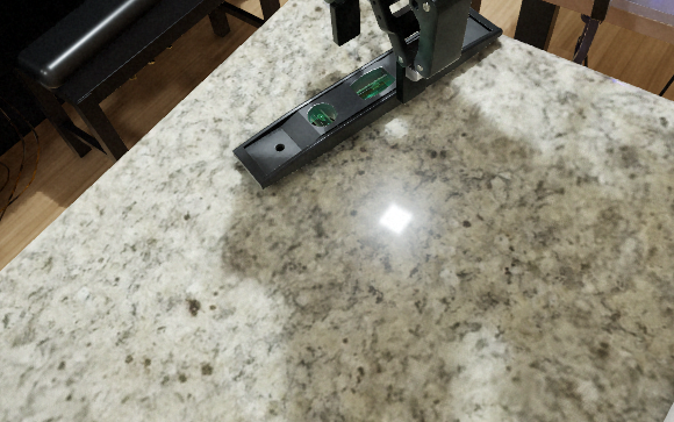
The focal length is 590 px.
Q1. Work out how far the surface at x=341, y=15 is from the camera's viewpoint. [inches]
A1. about 16.5 inches

Q2. I need to know which is nearer the camera, the piano bench seen at x=67, y=22 or the surface at x=603, y=316.
A2. the surface at x=603, y=316

Q3. How far into the scene is the surface at x=116, y=2, counting from the camera? [inches]
A3. about 48.5 inches

Q4. So how far away from us is the surface at x=83, y=51 in this picture? [inches]
A4. about 46.7 inches

